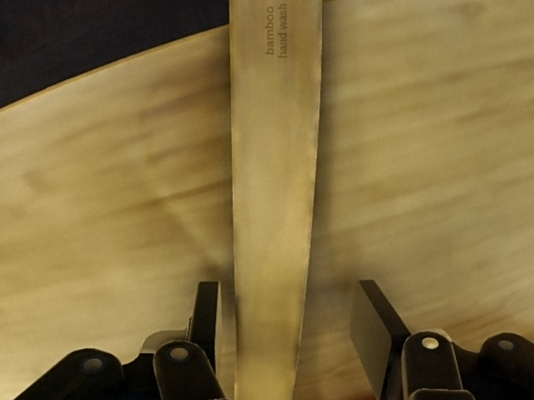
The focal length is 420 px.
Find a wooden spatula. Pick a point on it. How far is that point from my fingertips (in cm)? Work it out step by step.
Where the fingertips would meet: at (287, 303), depth ≈ 13.4 cm
Wooden spatula: at (269, 346), depth ≈ 11.9 cm
Ahead = object depth - fingertip depth = 11.9 - 13.4 = -1.5 cm
Right of the fingertips ≈ -0.7 cm
Down from the fingertips ≈ 0.9 cm
Distance = √(ahead² + right² + down²) = √((-1.5)² + (-0.7)² + 0.9²) = 1.9 cm
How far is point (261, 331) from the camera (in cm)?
11.8
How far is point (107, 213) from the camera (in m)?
0.128
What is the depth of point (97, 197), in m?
0.125
